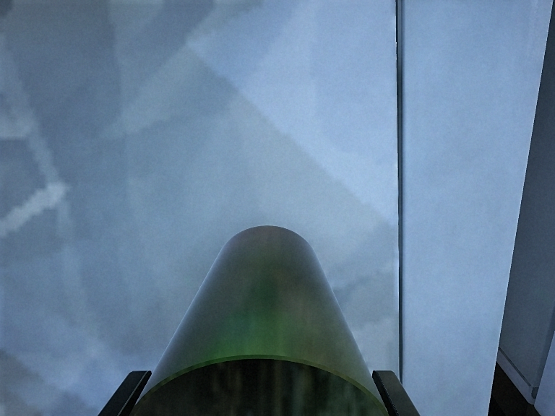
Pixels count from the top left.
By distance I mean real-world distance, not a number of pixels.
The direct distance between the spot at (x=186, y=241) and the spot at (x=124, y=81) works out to 10.4 centimeters.
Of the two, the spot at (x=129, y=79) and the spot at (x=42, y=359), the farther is the spot at (x=42, y=359).
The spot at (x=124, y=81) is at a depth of 17.6 centimeters.
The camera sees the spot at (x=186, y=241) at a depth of 21.4 centimeters.
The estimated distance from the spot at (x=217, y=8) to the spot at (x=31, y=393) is 33.9 centimeters.
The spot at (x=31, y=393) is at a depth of 27.2 centimeters.
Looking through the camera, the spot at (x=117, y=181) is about 19.7 centimeters away.
